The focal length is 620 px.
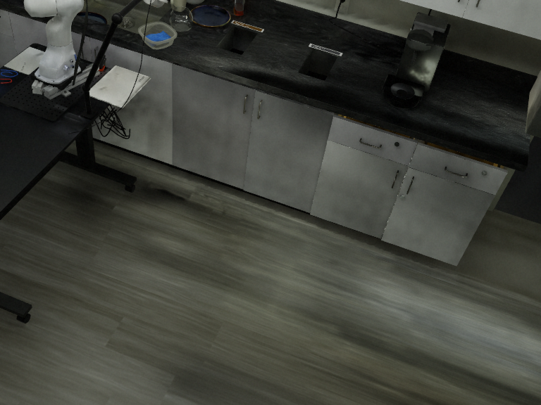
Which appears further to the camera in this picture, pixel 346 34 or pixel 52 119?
pixel 346 34

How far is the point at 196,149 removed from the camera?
351.7 centimetres

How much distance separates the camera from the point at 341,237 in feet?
11.75

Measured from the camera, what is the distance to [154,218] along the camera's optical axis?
11.543 ft

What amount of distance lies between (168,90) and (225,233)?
84.1 centimetres

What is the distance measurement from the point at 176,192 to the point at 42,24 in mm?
1155

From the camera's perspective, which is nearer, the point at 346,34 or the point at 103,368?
the point at 103,368

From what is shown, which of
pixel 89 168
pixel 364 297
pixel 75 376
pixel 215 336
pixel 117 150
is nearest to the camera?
pixel 75 376

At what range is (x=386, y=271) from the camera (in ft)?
11.31

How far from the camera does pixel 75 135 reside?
2819 millimetres

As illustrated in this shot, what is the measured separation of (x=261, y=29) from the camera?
3381mm

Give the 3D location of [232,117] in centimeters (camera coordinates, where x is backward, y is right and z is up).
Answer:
(-326.8, -20.1, 44.4)

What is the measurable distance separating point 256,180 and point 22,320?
1406 mm

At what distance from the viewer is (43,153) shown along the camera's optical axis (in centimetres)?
271.5

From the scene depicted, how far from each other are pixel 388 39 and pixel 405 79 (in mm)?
322

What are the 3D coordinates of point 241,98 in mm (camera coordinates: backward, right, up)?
(-3159, -148, 529)

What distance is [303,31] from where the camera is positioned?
11.206 ft
